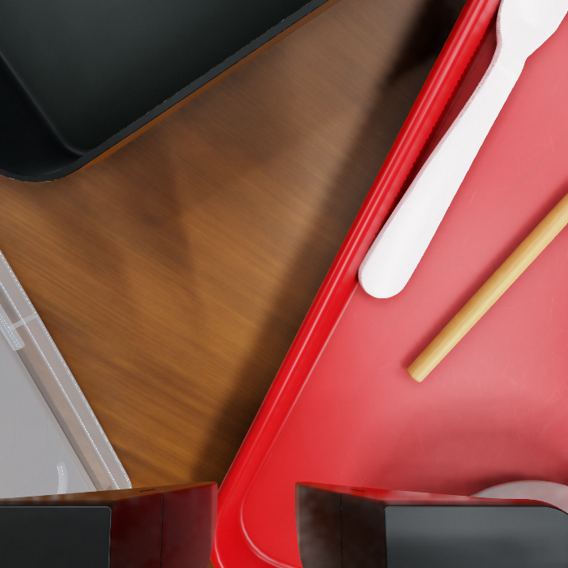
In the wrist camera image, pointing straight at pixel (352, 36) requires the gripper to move up.
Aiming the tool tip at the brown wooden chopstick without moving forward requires ten centimetres to the right and seven centimetres up.
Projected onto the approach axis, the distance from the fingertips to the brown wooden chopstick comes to four centimetres.
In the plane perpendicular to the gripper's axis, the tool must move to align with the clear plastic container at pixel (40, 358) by ten centimetres to the left and three centimetres up.
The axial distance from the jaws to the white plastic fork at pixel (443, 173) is two centimetres.
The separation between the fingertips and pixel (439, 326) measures eleven centimetres.
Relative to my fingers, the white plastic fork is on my right.
